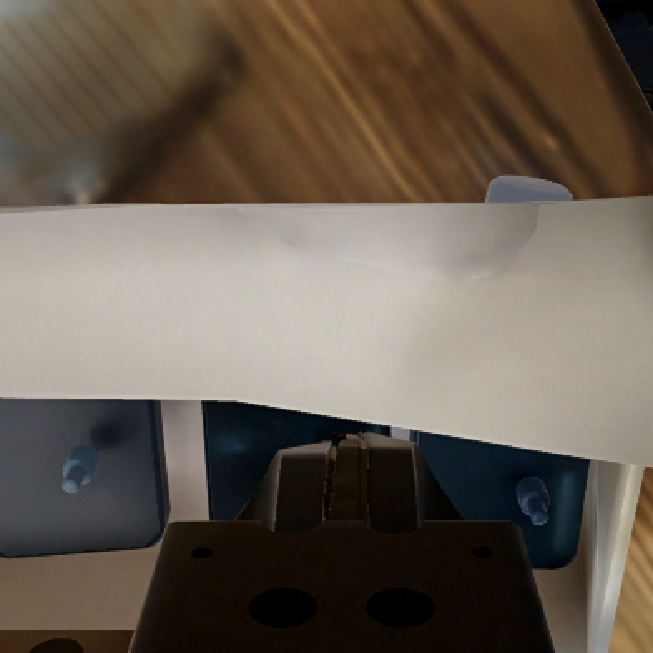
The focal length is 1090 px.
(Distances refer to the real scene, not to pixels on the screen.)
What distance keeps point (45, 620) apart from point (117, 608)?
0.69 inches

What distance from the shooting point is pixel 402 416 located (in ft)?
0.665

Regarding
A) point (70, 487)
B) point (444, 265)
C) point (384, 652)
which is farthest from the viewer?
point (70, 487)

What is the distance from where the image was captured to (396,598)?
0.311ft

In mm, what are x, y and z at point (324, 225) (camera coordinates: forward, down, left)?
(198, -18, 0)

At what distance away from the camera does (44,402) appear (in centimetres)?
26.8

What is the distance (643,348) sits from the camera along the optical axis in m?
0.196

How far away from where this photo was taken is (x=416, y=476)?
154 mm

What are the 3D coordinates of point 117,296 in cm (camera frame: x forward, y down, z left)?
(20.1, -0.5, 3.8)

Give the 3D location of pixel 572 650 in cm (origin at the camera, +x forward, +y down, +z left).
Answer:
(26.0, 7.9, -6.0)

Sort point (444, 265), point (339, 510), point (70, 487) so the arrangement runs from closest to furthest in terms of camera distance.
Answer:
1. point (339, 510)
2. point (444, 265)
3. point (70, 487)

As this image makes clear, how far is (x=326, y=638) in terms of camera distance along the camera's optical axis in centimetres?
8.8

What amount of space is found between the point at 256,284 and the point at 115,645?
10.3 centimetres

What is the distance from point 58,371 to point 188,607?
0.394ft

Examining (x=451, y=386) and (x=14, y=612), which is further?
(x=14, y=612)

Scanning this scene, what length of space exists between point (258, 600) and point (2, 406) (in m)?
0.189

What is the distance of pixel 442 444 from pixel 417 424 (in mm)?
69

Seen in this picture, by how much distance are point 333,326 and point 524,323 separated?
35 millimetres

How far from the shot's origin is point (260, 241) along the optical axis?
0.199 meters

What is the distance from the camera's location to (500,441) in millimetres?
201

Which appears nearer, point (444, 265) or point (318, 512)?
point (318, 512)

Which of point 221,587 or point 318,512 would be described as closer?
point 221,587

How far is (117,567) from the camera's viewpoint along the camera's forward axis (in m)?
0.292
